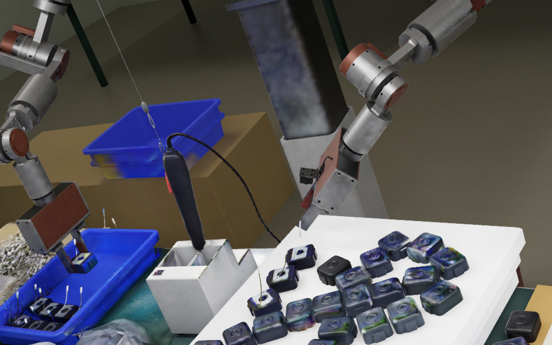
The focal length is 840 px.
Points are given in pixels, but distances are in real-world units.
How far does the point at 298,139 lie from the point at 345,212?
0.21 m

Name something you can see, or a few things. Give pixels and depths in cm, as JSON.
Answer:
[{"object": "black housing", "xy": [523, 326], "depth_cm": 133.1}]

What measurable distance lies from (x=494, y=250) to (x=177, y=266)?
640 mm

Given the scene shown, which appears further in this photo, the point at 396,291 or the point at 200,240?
the point at 200,240

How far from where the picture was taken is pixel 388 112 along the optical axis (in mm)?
1452

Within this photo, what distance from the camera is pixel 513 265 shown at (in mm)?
1437

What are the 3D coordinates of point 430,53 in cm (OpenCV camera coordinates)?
(26.6, -20.5, 145.1)

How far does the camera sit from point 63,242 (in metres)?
2.23

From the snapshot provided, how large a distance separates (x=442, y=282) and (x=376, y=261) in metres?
0.15

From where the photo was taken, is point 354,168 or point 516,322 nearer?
point 516,322

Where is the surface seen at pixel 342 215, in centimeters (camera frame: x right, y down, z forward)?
(15.4, 9.9, 195.4)

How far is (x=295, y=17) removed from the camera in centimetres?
174.6

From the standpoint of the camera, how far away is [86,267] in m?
1.80

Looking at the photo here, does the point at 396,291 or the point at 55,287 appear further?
the point at 55,287

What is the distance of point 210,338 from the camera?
146.0 centimetres

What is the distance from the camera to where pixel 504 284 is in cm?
140.9

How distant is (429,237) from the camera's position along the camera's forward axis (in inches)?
57.29

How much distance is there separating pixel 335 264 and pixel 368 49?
14.86 inches
